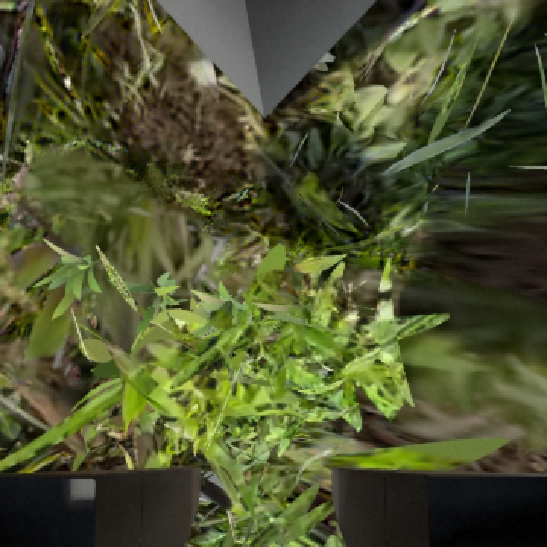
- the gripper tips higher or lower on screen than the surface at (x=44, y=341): lower
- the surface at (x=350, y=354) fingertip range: 7.7 centimetres
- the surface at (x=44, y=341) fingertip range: 16.0 centimetres
